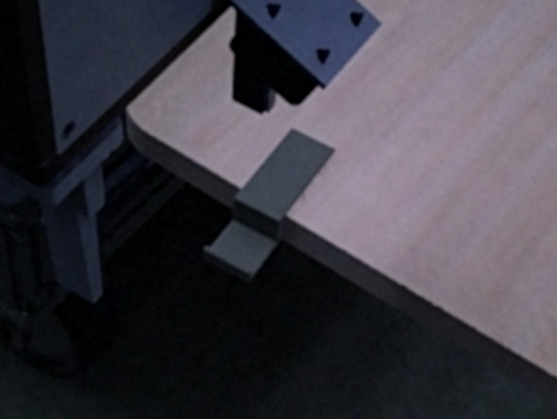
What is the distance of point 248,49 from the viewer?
11.74 inches

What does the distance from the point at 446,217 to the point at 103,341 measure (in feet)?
1.949

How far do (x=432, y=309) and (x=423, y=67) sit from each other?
0.131 metres

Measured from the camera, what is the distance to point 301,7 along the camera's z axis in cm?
29.3

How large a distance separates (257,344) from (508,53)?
655mm

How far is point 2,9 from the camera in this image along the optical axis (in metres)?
0.224

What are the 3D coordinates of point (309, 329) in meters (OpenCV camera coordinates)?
(0.031, 0.116, 1.186)

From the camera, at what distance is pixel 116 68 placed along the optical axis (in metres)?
0.265

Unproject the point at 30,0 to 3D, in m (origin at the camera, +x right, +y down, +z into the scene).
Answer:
(-0.046, -0.038, 0.224)

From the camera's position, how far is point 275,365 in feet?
3.796

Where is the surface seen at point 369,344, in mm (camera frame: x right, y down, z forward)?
(88, 131, 1179)

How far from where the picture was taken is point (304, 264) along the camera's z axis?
1234 millimetres

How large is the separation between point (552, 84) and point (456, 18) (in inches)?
2.29

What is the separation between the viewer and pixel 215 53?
21.51 inches

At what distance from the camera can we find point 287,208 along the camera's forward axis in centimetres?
48.8

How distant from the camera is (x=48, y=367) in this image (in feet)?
3.568

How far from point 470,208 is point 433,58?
89 mm
